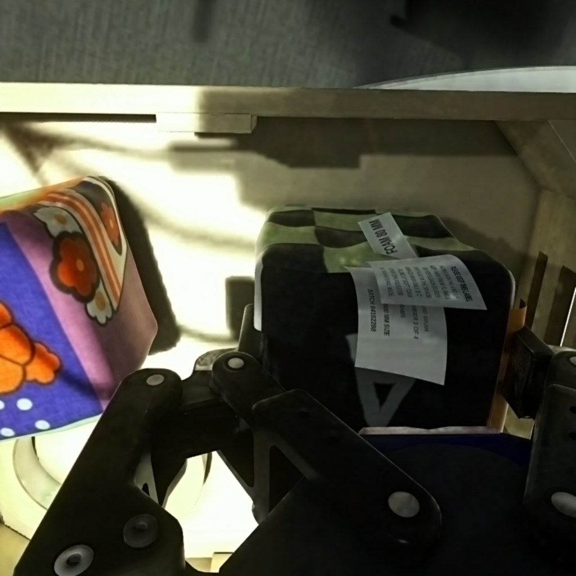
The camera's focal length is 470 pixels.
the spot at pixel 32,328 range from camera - 0.148m
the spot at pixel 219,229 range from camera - 0.216m
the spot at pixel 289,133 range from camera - 0.201m
